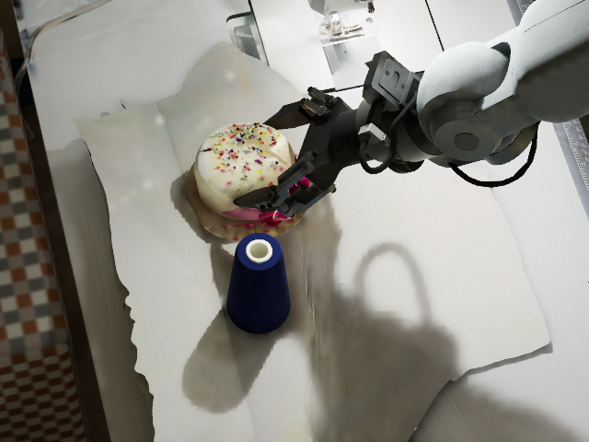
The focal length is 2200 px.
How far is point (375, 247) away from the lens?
214.3cm

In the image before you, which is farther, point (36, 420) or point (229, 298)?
point (36, 420)

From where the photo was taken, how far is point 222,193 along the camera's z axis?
208.9 centimetres

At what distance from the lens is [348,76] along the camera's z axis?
225.6 cm

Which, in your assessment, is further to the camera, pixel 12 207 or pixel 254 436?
pixel 12 207

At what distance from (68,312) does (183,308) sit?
0.95 meters

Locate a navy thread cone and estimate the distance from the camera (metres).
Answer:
(257, 275), 1.985 metres

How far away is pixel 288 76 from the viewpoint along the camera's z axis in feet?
7.41

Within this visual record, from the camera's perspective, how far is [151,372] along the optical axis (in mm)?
2014

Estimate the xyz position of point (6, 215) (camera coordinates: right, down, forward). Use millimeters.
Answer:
(-286, -6, 2187)

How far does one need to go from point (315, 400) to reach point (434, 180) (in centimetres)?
26.7

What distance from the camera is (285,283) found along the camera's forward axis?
2028 millimetres

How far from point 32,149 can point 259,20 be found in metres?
0.91

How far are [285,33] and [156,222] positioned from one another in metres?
0.29

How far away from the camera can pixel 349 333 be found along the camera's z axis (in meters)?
2.10

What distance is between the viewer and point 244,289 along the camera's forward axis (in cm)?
200.9

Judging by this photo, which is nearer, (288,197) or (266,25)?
(288,197)

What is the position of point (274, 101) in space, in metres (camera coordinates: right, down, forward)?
(-0.020, -0.120, 2.212)
